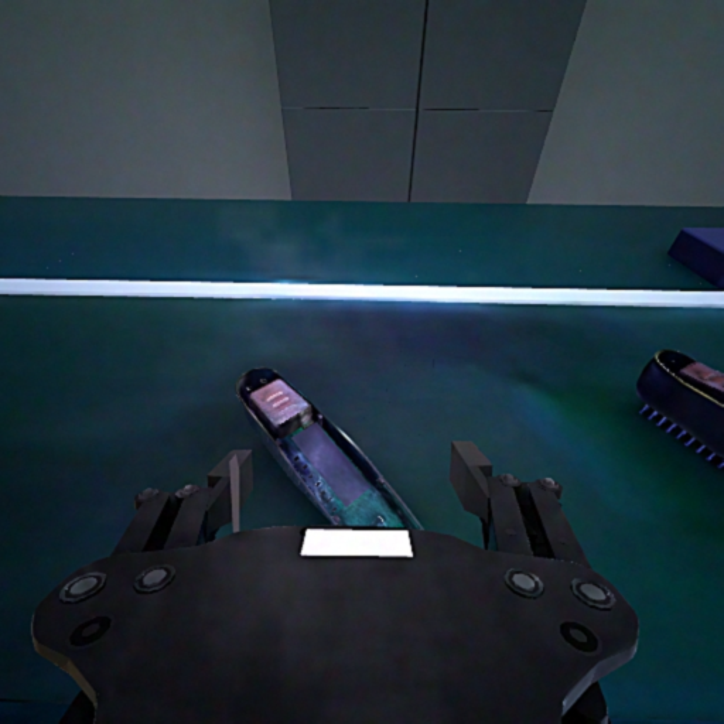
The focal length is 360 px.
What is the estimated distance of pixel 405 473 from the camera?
278 mm

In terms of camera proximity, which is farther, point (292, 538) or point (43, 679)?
point (43, 679)

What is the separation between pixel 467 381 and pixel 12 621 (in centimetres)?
36.6

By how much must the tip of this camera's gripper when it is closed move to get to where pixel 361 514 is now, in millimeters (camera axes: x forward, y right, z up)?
(92, 3, -57)

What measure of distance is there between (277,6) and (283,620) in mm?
1098

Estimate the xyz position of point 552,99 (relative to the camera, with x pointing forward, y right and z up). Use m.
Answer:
(0.869, 0.465, 0.641)

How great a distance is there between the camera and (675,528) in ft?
0.811

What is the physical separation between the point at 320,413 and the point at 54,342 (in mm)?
350

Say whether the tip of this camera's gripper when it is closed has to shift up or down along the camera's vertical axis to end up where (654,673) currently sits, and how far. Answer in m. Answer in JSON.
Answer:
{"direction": "down", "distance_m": 0.129}

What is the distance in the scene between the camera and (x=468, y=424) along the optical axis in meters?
0.314

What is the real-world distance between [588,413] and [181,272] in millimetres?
536

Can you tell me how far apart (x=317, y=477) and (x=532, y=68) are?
105.9 centimetres

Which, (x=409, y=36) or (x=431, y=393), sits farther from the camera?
(x=409, y=36)

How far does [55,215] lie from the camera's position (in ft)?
2.248

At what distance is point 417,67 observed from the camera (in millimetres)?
834

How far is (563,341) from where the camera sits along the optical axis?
40.7 cm

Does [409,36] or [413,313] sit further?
[409,36]

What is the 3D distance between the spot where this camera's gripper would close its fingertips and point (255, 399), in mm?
150

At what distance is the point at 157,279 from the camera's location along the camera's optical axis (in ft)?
1.636

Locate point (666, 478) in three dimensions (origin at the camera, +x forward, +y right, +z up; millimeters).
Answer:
(276, 237, -91)

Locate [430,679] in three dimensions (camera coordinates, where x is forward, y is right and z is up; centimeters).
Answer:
(4.3, 0.8, -3.8)

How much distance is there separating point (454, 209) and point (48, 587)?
781 millimetres

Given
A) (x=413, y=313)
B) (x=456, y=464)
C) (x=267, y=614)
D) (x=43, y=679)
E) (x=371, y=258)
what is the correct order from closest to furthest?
(x=267, y=614)
(x=456, y=464)
(x=43, y=679)
(x=413, y=313)
(x=371, y=258)

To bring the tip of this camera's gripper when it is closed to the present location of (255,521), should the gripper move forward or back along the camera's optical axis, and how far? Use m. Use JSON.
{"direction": "forward", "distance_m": 0.121}

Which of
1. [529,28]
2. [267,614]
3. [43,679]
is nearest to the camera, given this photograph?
[267,614]

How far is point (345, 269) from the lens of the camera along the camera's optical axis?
0.526 m

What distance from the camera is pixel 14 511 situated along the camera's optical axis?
0.828 feet
